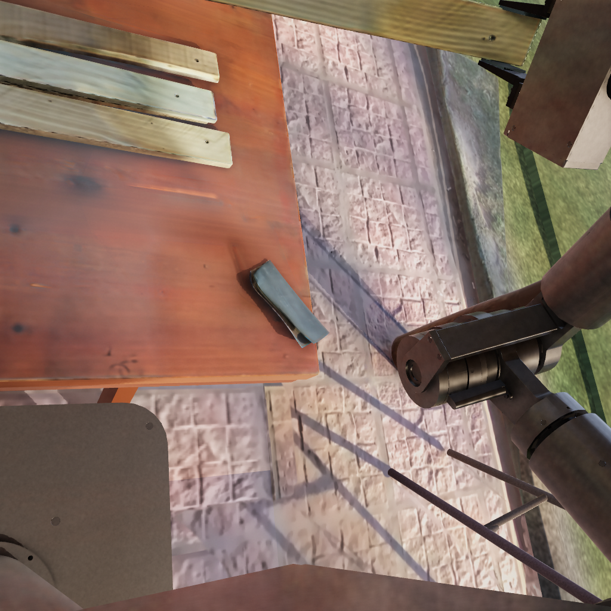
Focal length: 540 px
Which is closer: the folded grey sheet at <265, 278>, pixel <457, 219>? -> folded grey sheet at <265, 278>
which one is more distant the wooden plank at <116, 82> or pixel <375, 53> -> pixel <375, 53>
Am I right that pixel <397, 507> is closer to the camera than pixel <61, 453>, or not? -> No
